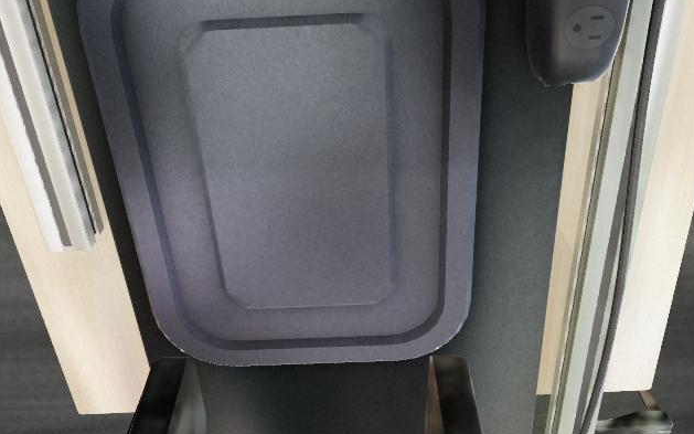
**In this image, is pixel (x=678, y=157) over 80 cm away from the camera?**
No.

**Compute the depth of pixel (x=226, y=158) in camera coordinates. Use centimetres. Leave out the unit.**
52.3

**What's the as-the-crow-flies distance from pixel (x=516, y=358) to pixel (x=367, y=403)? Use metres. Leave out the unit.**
0.158

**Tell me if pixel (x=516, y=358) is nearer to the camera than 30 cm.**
No.

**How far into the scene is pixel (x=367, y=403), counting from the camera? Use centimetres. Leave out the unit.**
68.1

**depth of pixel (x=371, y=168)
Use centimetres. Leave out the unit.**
52.7

